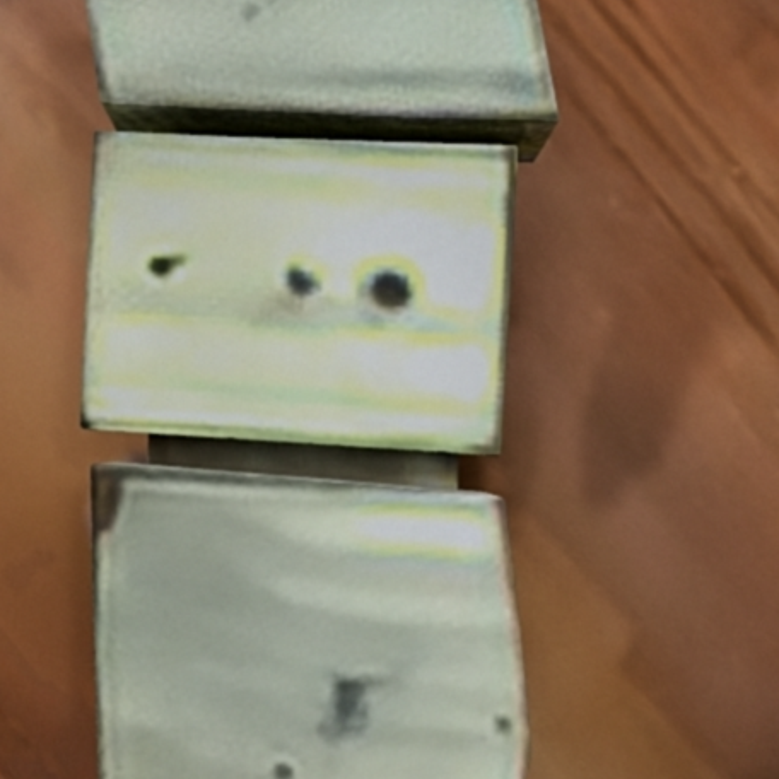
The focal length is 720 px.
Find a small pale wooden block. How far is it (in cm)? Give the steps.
Location: (197, 238)
Edge pixels: (87, 279), (510, 301)
Apparent span = √((510 - 87)² + (301 - 279)²) = 424 px
Physical span ≈ 6.4 cm
Distance = focal length × physical span / apparent span = 720 × 6.4 / 424 = 10.9 cm
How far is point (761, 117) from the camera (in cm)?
16.2
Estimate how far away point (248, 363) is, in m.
0.109
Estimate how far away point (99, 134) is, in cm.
11.0
